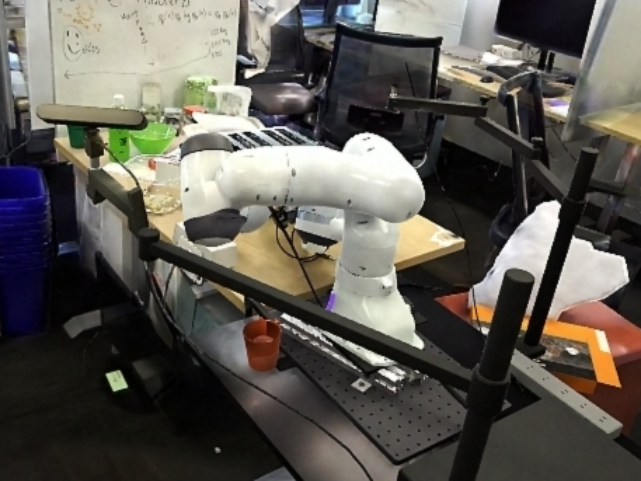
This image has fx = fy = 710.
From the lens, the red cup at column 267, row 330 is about 4.7ft away.
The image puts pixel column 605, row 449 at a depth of 4.0ft.
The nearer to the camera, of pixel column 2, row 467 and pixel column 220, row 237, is pixel column 220, row 237.
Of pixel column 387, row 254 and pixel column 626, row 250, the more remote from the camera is pixel column 626, row 250.
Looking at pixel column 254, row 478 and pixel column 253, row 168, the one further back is pixel column 254, row 478.
